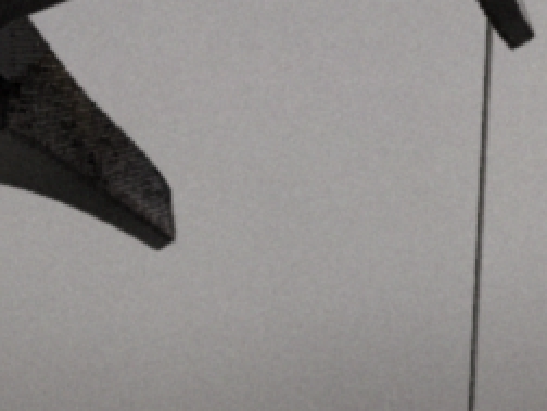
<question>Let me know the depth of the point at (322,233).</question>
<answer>~93.2 cm</answer>
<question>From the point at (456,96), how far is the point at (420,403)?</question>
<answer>~16.9 cm</answer>
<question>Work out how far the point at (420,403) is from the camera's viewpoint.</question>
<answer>~97.3 cm</answer>
